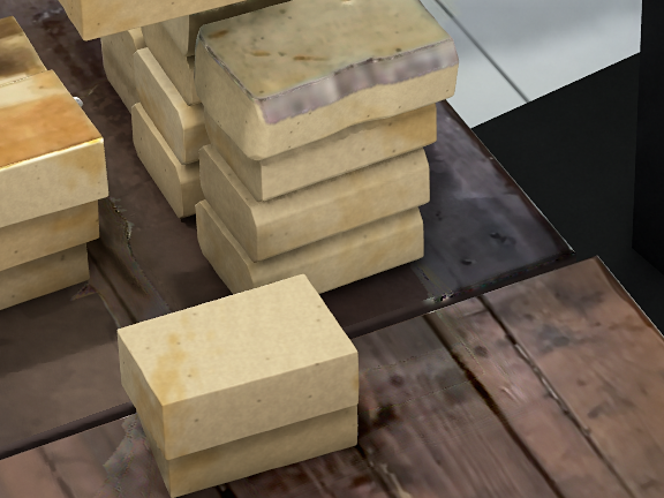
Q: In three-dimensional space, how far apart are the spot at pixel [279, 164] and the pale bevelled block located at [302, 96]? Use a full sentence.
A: Going straight from the spot at pixel [279, 164] to the pale bevelled block located at [302, 96] covers 0.06 meters.
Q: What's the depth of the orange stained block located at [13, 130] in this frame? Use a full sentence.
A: The scene depth at the orange stained block located at [13, 130] is 2.39 meters.
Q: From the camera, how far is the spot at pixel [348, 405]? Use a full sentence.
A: From where the picture was taken, the spot at pixel [348, 405] is about 2.32 meters away.
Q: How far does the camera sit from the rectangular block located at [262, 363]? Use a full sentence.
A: The photo places the rectangular block located at [262, 363] at a depth of 2.28 meters.
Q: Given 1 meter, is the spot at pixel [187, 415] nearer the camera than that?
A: no
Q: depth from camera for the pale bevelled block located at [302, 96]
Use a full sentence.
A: The photo places the pale bevelled block located at [302, 96] at a depth of 2.34 meters.
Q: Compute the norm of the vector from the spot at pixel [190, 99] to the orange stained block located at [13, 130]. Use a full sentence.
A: The spot at pixel [190, 99] and the orange stained block located at [13, 130] are 0.14 meters apart.
